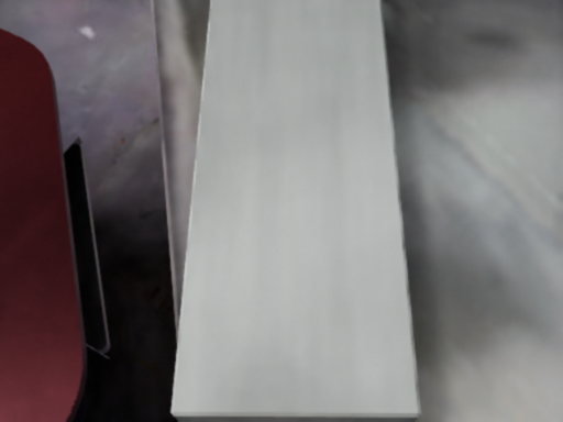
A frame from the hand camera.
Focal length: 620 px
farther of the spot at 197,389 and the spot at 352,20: The spot at 352,20
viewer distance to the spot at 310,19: 16 cm
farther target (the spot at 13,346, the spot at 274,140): The spot at 13,346
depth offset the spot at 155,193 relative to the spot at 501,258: 62 cm
